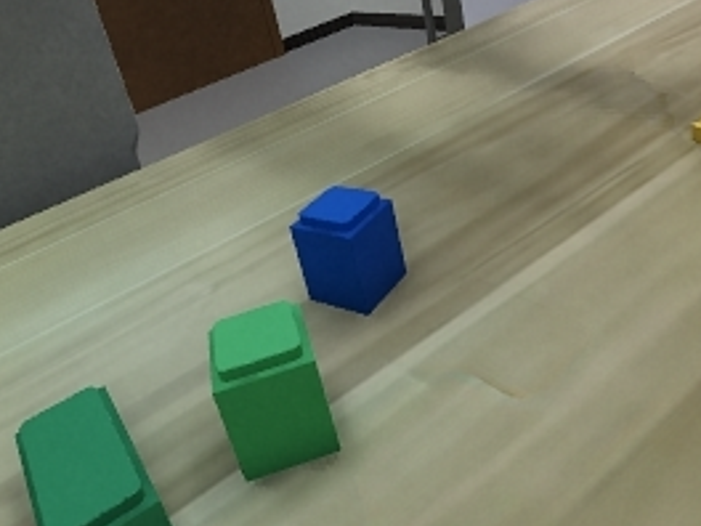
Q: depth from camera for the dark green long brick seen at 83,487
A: About 204 mm from the camera.
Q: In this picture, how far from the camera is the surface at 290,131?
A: 483 mm, roughly.
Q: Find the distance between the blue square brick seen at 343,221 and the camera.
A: It's roughly 263 mm from the lens.
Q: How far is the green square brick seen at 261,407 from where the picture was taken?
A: It's about 210 mm away.
